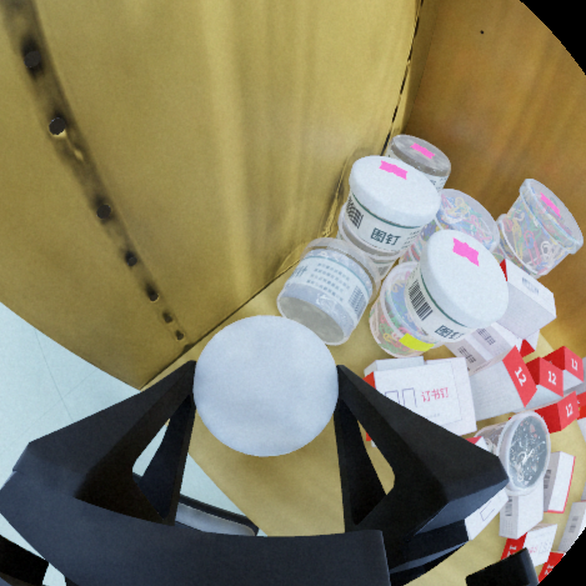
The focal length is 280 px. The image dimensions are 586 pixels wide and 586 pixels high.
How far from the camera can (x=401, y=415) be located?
65 millimetres

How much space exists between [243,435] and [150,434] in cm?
4.0

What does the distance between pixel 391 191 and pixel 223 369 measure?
0.126m

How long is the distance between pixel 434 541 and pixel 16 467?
0.090m

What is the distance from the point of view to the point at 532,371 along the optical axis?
137 mm

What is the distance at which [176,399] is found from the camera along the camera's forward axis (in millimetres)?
79

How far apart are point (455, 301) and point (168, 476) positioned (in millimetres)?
138

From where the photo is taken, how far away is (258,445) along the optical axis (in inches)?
3.51

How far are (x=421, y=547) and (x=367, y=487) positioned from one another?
1.60 inches

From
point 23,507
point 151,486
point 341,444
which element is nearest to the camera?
point 23,507

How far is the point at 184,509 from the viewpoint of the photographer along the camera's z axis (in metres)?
0.528

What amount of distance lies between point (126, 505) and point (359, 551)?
0.167 ft

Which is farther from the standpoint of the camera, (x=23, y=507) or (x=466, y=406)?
(x=466, y=406)

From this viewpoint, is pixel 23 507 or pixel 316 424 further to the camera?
pixel 316 424

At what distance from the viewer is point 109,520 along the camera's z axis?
2.5cm

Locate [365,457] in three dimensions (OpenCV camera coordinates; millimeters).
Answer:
(28, 59, 86)

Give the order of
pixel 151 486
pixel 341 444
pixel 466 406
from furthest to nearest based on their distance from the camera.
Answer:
1. pixel 466 406
2. pixel 341 444
3. pixel 151 486

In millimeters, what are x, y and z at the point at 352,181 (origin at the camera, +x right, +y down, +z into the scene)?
(36, -63, 148)

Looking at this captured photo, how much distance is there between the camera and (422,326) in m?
0.143

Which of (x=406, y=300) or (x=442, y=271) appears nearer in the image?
(x=442, y=271)

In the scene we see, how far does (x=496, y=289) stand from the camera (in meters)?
0.122

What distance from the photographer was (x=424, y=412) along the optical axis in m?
0.125

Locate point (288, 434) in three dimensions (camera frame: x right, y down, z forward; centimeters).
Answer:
(-0.1, 5.2, 9.3)
